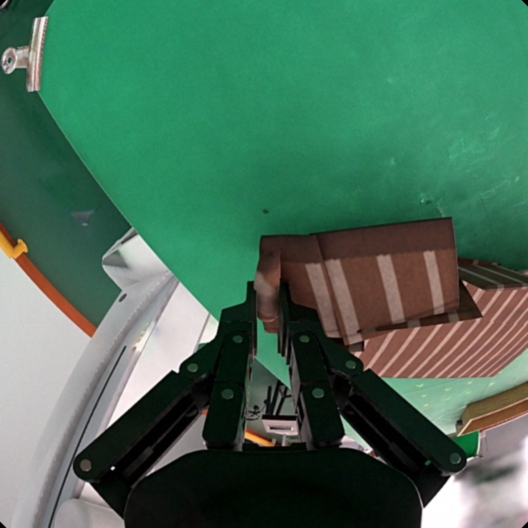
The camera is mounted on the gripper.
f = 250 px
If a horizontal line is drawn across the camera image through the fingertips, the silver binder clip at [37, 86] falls above it.
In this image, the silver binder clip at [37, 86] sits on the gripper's left.
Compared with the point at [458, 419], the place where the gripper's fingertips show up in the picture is higher.
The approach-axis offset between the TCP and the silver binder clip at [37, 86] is 5.8 centimeters.
